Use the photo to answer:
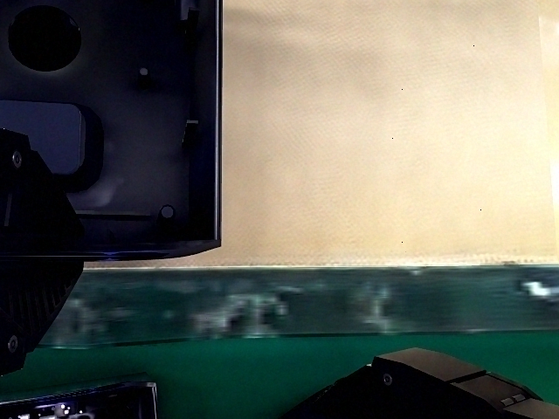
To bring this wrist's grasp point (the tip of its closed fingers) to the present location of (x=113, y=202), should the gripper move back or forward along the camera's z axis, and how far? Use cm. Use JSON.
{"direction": "forward", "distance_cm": 3.7}

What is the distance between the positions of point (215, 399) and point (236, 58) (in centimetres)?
26.2

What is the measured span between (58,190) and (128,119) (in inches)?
2.79

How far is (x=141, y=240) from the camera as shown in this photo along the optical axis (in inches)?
9.42

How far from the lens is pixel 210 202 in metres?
0.208

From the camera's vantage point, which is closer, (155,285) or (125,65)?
(125,65)

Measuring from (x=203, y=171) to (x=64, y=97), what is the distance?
0.235 ft

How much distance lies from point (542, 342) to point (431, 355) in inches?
12.59

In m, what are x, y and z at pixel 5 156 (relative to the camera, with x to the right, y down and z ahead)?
(-0.073, -0.014, 0.152)

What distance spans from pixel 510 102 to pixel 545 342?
21.1 cm

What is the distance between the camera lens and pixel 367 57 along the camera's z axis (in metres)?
0.472

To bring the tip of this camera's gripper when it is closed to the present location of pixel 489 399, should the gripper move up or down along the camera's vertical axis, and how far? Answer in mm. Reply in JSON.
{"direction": "down", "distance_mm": 48}

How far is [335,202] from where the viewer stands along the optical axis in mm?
452

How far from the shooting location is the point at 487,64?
0.497 metres

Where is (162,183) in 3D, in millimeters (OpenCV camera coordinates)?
(-50, -11, 245)

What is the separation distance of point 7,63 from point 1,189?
111mm

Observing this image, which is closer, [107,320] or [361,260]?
[107,320]

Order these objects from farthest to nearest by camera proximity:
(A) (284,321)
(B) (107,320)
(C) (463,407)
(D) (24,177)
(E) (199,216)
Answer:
1. (A) (284,321)
2. (B) (107,320)
3. (E) (199,216)
4. (C) (463,407)
5. (D) (24,177)

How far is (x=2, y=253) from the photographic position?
161 millimetres

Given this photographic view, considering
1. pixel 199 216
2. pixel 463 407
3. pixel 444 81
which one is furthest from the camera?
pixel 444 81

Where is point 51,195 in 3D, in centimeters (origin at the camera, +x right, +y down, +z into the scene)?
(-7.3, -0.4, 18.1)

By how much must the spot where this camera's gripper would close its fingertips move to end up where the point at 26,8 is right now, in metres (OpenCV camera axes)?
(-0.024, -0.100, 0.040)

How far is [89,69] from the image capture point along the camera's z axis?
9.63 inches

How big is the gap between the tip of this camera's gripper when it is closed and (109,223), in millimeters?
38

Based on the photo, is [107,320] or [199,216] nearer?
[199,216]

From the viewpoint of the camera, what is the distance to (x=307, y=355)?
44.3 centimetres

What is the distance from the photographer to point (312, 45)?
0.462 meters
